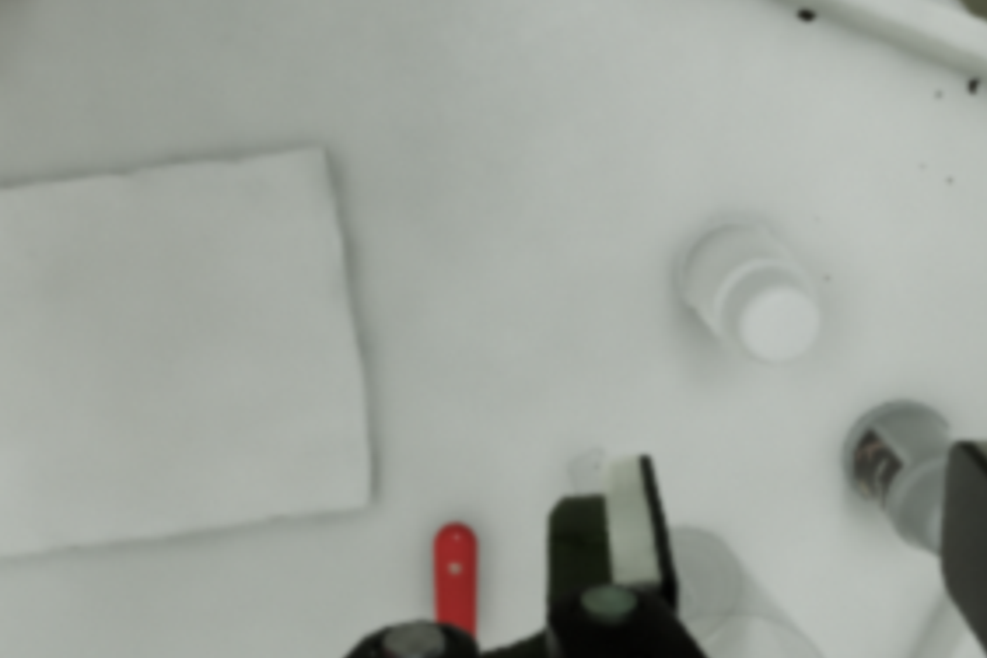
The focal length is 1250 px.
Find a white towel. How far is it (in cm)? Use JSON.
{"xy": [204, 299], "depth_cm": 45.5}
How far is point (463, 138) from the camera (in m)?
0.447
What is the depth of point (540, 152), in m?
0.451
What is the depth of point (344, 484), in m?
0.484
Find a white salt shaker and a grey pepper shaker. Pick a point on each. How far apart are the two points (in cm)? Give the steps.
White salt shaker: at (705, 288), depth ~ 43.8 cm
Grey pepper shaker: at (883, 442), depth ~ 48.1 cm
Offset across the image ~ 9.3 cm
Depth offset = 48.1 - 43.8 = 4.3 cm
Distance = sqrt(offset across the image**2 + depth offset**2) = sqrt(9.3**2 + 4.3**2) = 10.2 cm
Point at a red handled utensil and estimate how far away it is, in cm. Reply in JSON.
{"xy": [456, 544], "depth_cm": 49.1}
